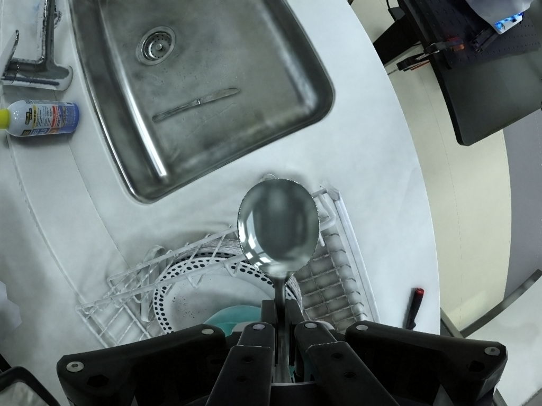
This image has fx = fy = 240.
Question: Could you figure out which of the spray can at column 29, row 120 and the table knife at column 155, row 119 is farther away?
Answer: the table knife

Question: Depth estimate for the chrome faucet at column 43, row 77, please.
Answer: 10.3 inches

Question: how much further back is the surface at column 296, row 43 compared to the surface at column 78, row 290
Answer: 3.5 inches

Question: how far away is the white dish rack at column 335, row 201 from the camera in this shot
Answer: 9.8 inches

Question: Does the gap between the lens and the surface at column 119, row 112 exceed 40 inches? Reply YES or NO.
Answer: NO

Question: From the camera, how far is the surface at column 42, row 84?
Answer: 10.6 inches

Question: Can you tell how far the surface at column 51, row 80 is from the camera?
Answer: 11.2 inches

